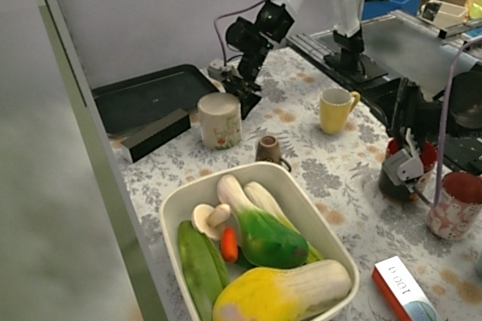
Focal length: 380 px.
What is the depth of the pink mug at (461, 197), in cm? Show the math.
Real size ≈ 14.0 cm
Endpoints: (444, 237), (472, 173)
Size in pixels = √((472 − 444)² + (237 − 173)²) = 70 px
Distance from the camera = focal length × real size ÷ size in pixels = 380 × 14.0 ÷ 70 = 76.0 cm
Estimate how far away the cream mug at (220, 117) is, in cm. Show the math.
Real size ≈ 14.8 cm
Endpoints: (217, 92), (225, 149)
Size in pixels = √((225 − 217)² + (149 − 92)²) = 58 px
Distance from the camera = focal length × real size ÷ size in pixels = 380 × 14.8 ÷ 58 = 97.0 cm
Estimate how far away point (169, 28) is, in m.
1.21
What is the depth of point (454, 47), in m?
1.44
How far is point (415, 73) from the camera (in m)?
1.27
